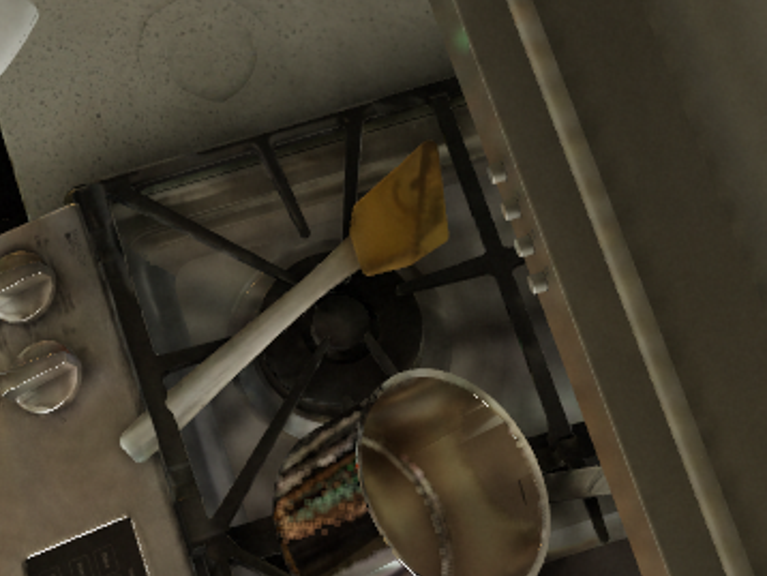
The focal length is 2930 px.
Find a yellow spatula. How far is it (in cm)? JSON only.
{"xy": [382, 234], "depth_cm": 204.1}
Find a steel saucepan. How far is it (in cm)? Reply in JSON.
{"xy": [420, 452], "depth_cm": 199.3}
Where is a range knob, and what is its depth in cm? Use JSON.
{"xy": [48, 384], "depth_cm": 202.5}
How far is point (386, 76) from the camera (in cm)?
214.6
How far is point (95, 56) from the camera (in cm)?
215.0
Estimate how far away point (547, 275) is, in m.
1.240
